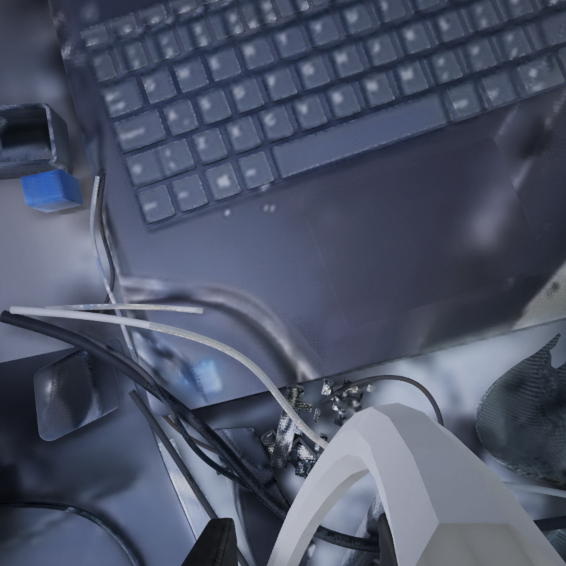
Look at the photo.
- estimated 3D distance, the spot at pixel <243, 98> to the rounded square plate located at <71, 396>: 17.9 centimeters
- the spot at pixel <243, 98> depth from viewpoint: 24.8 centimeters
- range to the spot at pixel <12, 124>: 25.6 centimeters
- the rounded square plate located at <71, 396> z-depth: 22.6 centimeters
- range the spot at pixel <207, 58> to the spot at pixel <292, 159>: 7.0 centimeters
